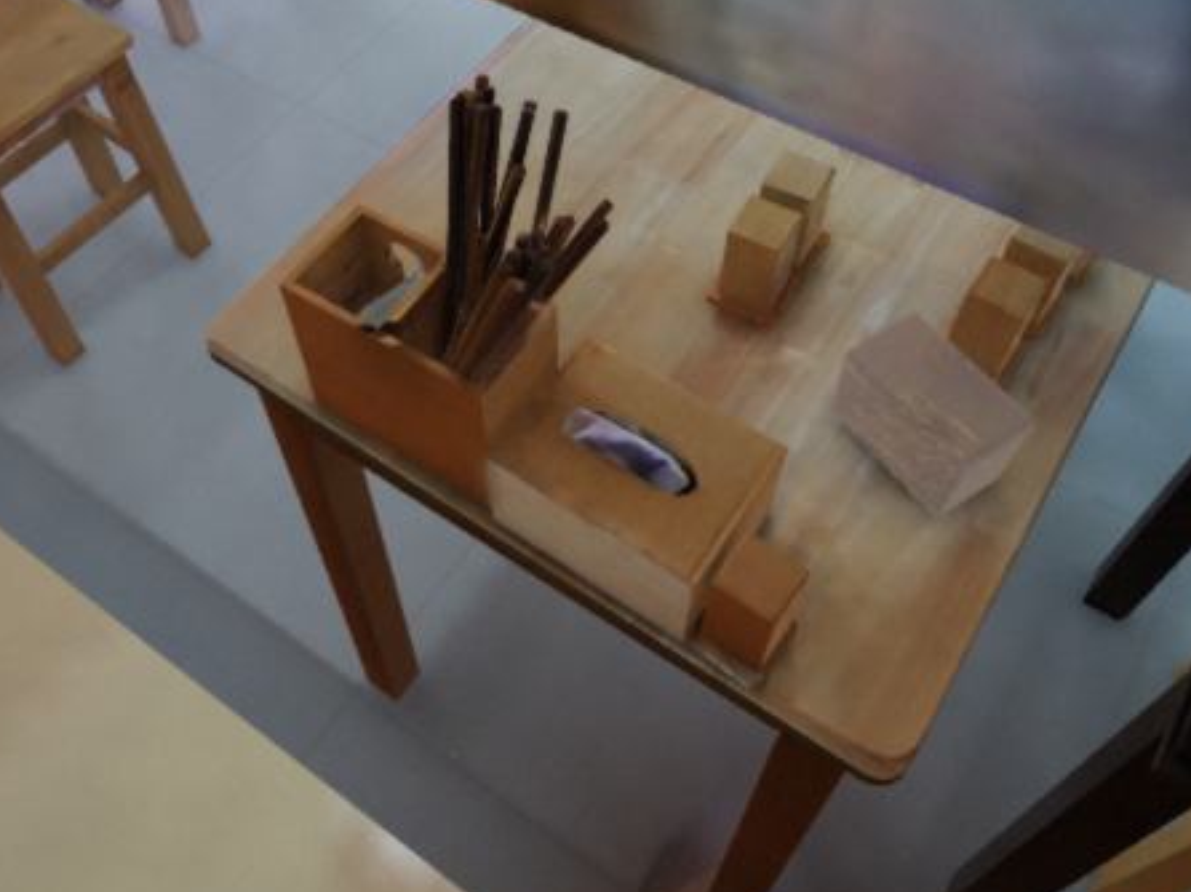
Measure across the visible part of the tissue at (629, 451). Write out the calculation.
Actual size ≈ 8.8 cm
Edge pixels: (567, 416), (686, 483)
Size in pixels = √((686 - 567)² + (483 - 416)²) = 137 px
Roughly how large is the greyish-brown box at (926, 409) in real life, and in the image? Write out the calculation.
Actual size ≈ 13.1 cm
Edge pixels: (860, 343), (995, 479)
Size in pixels = √((995 - 860)² + (479 - 343)²) = 192 px
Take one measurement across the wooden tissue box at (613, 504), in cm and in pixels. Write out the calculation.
Actual size ≈ 14.3 cm
Edge pixels: (571, 570), (687, 392)
Size in pixels = √((687 - 571)² + (570 - 392)²) = 212 px
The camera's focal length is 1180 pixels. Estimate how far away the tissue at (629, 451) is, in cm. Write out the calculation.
Depth = focal length · actual size / size in pixels = 1180 · 8.8 / 137 = 75.8 cm
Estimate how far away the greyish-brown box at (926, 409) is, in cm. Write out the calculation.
Depth = focal length · actual size / size in pixels = 1180 · 13.1 / 192 = 80.5 cm
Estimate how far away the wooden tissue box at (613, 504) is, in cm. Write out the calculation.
Depth = focal length · actual size / size in pixels = 1180 · 14.3 / 212 = 79.6 cm
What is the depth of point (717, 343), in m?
0.92
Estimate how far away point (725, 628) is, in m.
0.74
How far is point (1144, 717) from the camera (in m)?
0.90
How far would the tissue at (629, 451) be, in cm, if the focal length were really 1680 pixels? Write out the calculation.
Depth = focal length · actual size / size in pixels = 1680 · 8.8 / 137 = 107.9 cm
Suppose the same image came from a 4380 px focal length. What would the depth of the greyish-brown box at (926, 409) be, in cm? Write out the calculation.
Depth = focal length · actual size / size in pixels = 4380 · 13.1 / 192 = 298.8 cm
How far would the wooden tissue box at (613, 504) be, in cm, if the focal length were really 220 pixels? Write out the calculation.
Depth = focal length · actual size / size in pixels = 220 · 14.3 / 212 = 14.8 cm
